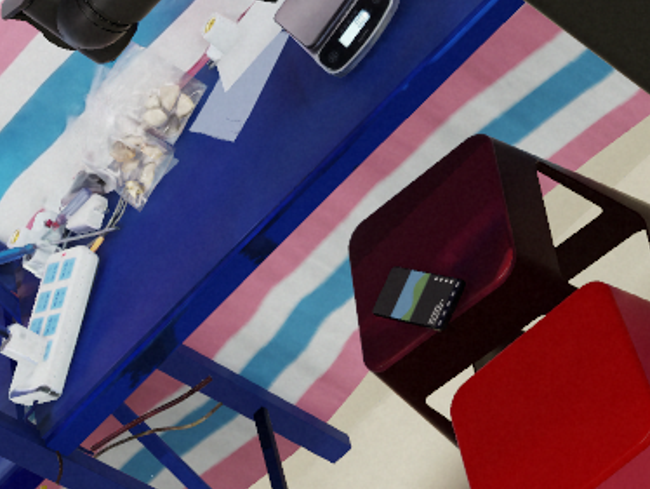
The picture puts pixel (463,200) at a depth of 292 cm.
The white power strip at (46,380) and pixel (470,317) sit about 59 cm from each other.
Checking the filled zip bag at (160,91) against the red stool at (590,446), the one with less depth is the red stool.
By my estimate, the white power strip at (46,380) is 295 cm from the camera.
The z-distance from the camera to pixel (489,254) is 282 cm.
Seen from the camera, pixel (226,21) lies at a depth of 304 cm.
